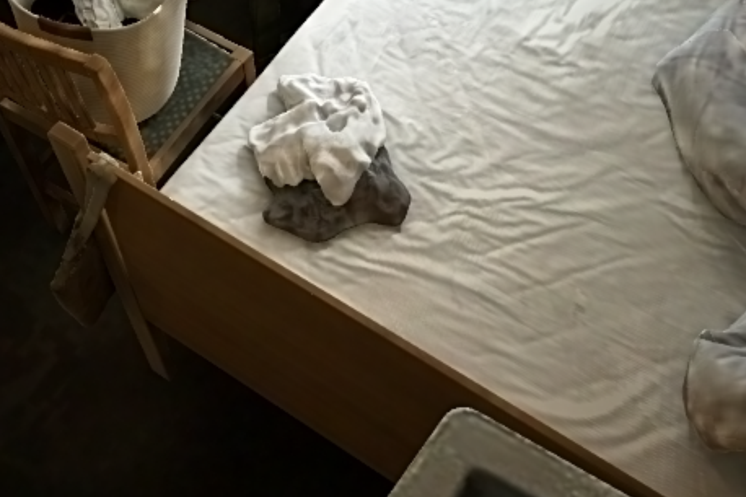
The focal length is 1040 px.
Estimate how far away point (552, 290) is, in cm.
214.9
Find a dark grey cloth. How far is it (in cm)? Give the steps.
Pixel: (307, 204)
Opposite edges: (264, 218), (402, 182)
Apparent span = sqrt((402 - 264)^2 + (218 - 182)^2) = 143 px
Real span ≈ 31.2 cm
Depth = focal length * real span / apparent span = 1040 * 31.2 / 143 = 226.9 cm
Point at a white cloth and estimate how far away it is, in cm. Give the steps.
Pixel: (318, 136)
Opposite edges: (283, 112), (371, 161)
Apparent span = sqrt((371 - 283)^2 + (161 - 112)^2) = 101 px
Real span ≈ 23.3 cm
Depth = focal length * real span / apparent span = 1040 * 23.3 / 101 = 239.9 cm
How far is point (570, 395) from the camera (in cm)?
204.6
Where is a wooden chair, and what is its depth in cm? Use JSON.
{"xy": [18, 88], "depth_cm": 234.2}
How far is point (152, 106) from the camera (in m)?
2.44
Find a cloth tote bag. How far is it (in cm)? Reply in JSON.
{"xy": [90, 295], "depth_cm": 238.2}
